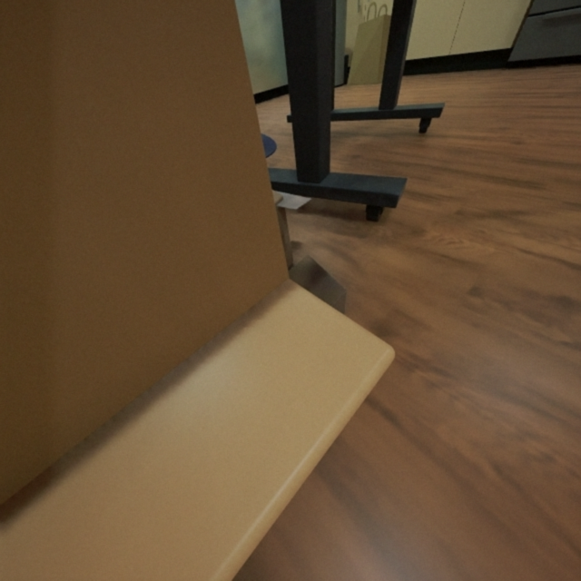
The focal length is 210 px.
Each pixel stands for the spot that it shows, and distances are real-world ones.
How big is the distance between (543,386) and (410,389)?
147 millimetres

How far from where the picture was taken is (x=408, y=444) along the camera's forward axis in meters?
0.227

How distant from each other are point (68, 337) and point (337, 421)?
17.0cm

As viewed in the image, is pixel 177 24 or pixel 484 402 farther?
pixel 484 402

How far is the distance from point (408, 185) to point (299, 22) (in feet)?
1.441

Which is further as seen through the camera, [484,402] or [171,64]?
[484,402]

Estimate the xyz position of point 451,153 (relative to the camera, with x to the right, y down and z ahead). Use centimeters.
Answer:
(53.4, -45.3, 69.3)

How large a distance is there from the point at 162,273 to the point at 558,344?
18.09 inches

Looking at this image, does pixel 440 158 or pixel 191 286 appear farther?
pixel 440 158

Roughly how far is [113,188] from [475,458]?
0.367 metres

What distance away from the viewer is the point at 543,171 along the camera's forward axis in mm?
549

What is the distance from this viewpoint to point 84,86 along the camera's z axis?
8.0 cm

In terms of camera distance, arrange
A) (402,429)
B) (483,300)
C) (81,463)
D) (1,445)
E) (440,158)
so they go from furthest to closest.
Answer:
(440,158)
(483,300)
(402,429)
(81,463)
(1,445)

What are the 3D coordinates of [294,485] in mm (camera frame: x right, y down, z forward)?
(2, 117, 126)

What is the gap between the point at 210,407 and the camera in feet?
0.521

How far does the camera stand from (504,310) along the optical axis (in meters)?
0.313

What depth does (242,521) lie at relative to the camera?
0.384 ft

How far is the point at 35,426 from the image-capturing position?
127 mm

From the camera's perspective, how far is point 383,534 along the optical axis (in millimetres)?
189

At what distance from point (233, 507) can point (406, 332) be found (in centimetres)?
28.5

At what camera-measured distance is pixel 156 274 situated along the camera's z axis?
0.133m

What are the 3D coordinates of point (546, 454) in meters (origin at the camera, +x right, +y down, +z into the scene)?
(0.255, 0.163, 0.208)

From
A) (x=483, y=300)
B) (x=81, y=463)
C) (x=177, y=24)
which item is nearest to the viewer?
(x=177, y=24)
